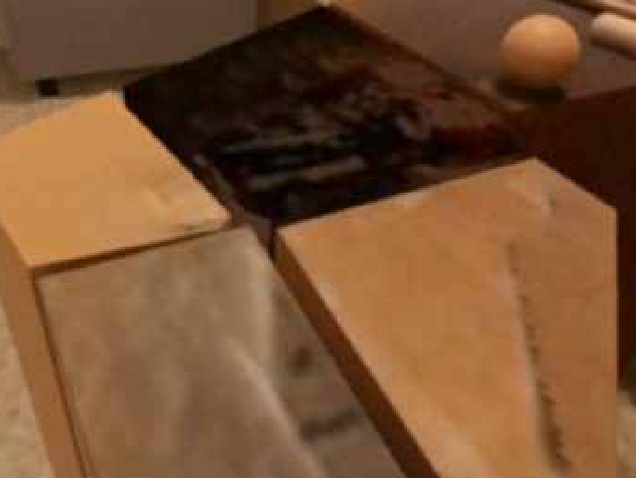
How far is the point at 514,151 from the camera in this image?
346 mm

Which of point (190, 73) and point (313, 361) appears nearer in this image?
point (313, 361)

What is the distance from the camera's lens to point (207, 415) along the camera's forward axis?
0.189 meters

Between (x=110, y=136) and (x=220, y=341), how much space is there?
16.0 centimetres

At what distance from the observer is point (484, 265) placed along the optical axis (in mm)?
260

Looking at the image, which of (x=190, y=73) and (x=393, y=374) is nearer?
(x=393, y=374)

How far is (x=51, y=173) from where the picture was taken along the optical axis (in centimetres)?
29.5

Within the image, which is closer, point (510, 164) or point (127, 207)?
point (127, 207)

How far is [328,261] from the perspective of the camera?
255 mm

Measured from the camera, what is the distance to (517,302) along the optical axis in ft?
0.794

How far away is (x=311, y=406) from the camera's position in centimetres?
19.5

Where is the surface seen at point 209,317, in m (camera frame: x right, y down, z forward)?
(-0.038, 0.027, 0.225)

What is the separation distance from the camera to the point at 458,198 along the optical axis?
30.2 cm

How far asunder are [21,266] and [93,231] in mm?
30

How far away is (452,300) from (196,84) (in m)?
0.226

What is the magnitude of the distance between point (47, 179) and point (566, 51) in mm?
299

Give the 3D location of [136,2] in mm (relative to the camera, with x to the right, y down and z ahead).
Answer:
(-389, -505, 1411)

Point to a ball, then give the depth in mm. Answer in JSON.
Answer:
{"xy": [555, 58], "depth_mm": 390}
